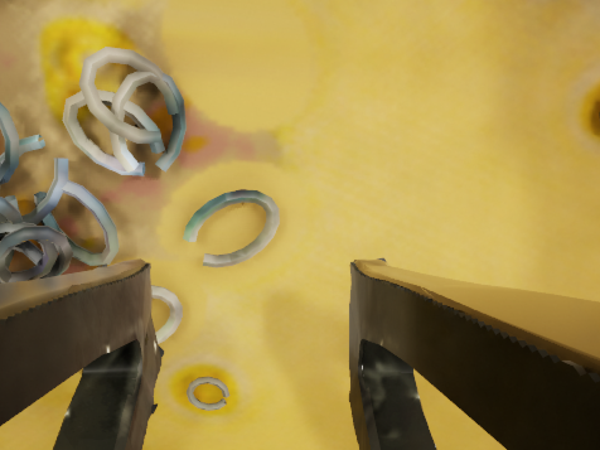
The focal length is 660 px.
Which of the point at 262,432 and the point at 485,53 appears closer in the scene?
the point at 485,53

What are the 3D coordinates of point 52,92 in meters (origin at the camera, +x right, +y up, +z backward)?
(-0.045, 0.024, -0.117)

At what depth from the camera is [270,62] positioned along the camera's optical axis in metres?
0.118

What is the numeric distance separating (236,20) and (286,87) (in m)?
0.015

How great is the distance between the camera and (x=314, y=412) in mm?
147

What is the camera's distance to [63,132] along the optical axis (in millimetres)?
120

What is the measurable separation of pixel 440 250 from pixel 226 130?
0.160 ft

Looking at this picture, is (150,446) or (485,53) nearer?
(485,53)

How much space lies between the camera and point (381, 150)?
0.125 meters

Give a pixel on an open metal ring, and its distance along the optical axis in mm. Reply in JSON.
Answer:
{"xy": [213, 208], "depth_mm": 124}

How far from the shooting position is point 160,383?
0.141m

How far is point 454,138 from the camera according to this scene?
0.412ft

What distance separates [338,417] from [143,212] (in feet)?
0.207

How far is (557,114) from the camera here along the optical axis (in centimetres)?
12.5

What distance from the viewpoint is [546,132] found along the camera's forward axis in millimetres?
127

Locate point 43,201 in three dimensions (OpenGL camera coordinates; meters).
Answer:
(-0.047, 0.004, -0.119)

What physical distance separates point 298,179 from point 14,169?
0.052 meters
